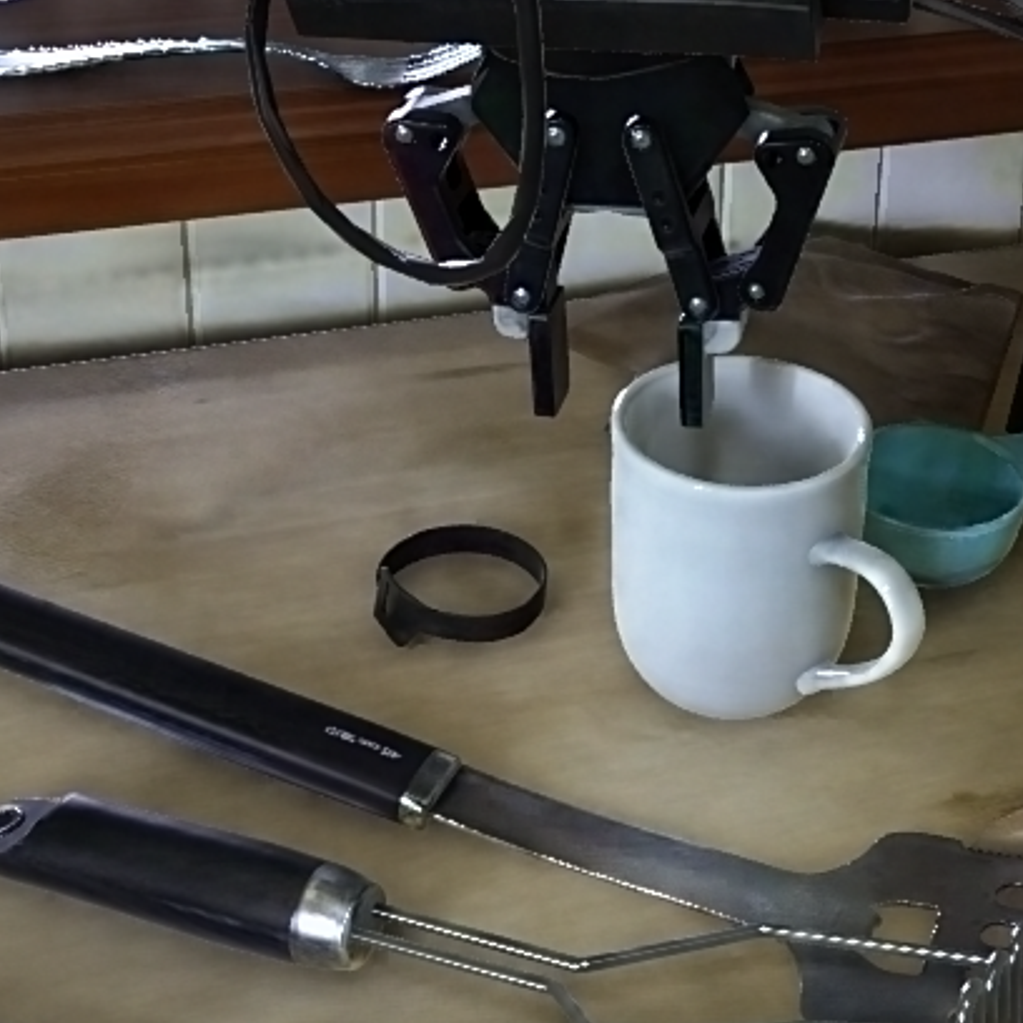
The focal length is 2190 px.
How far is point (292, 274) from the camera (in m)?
0.98
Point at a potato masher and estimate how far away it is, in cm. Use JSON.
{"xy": [31, 838], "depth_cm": 61.7}
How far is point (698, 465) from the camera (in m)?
0.74
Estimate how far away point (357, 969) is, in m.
0.61
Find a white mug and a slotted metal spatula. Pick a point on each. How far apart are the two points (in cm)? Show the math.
White mug: pixel (698, 608), depth ≈ 67.6 cm
Slotted metal spatula: pixel (292, 745), depth ≈ 66.1 cm
Difference across the image ≈ 12.8 cm
Depth difference = 67.6 − 66.1 = 1.5 cm
Total distance = √(difference across the image² + depth difference²) = √(12.8² + 1.5²) = 12.9 cm
